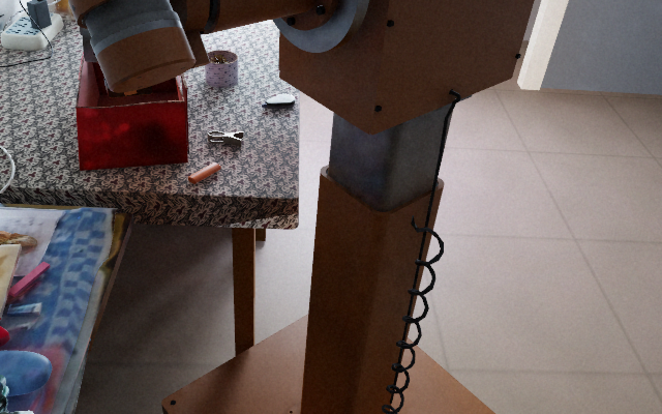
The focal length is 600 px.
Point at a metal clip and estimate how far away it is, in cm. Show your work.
Pixel: (237, 141)
Edges: (207, 137), (241, 139)
Span in the image = sqrt((241 - 207)^2 + (139 - 137)^2) = 34 px
Physical span ≈ 7.0 cm
Depth = focal length * physical span / span in the image = 600 * 7.0 / 34 = 123.5 cm
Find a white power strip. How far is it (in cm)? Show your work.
Pixel: (14, 37)
Edges: (3, 31), (58, 31)
Span in the image = 58 - 3 = 55 px
Physical span ≈ 13.0 cm
Depth = focal length * physical span / span in the image = 600 * 13.0 / 55 = 141.8 cm
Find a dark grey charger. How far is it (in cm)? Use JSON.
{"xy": [40, 6], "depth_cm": 145.6}
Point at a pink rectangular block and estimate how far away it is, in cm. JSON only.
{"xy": [27, 278], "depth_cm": 87.2}
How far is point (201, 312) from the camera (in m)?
1.82
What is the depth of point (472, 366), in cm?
173.9
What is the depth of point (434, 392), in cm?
135.8
